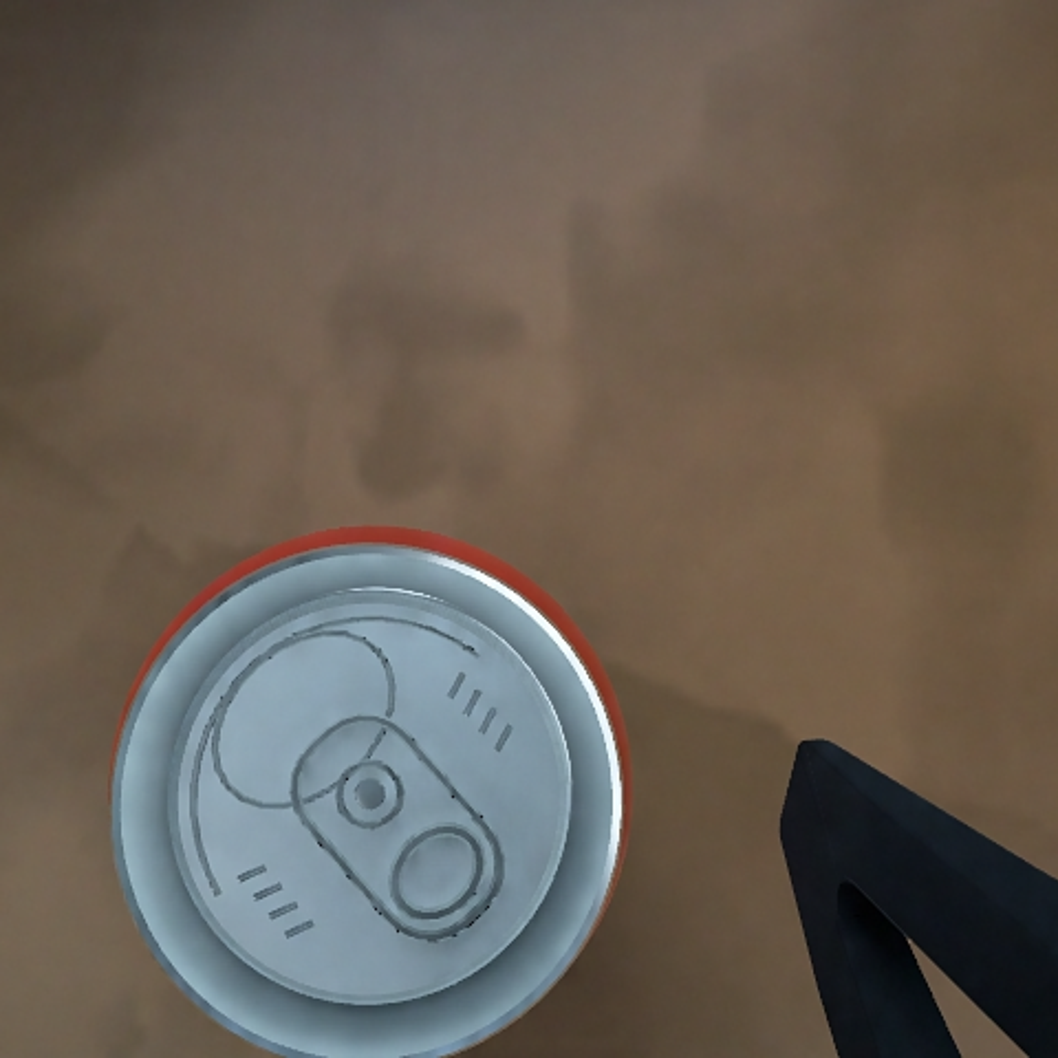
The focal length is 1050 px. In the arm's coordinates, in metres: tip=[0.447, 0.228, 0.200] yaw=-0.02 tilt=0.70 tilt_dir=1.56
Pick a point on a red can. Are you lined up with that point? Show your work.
Red can: at (395, 688)
Going straight down, the gripper lands at: (393, 752)
Gap right in the picture ≈ 0.001 m
Gap up in the picture ≈ 0.012 m
Picture right, in the arm's axes = (cos(yaw), sin(yaw)) = (cos(-0.02), sin(-0.02)) = (1.000, -0.020)
Picture up, in the arm's axes = (-sin(yaw), cos(yaw)) = (0.020, 1.000)
Move = gap right × picture right + gap up × picture up = 0.001 × (1.000, -0.020) + 0.012 × (0.020, 1.000) = (0.001, 0.012) m
Target = tip + move = (0.447, 0.228) + (0.001, 0.012) = (0.448, 0.240) m
Distance to move = √(0.001² + 0.012²) = 0.012 m
Lined up (within 0.02 m)? 0.012 < 0.02, so yes
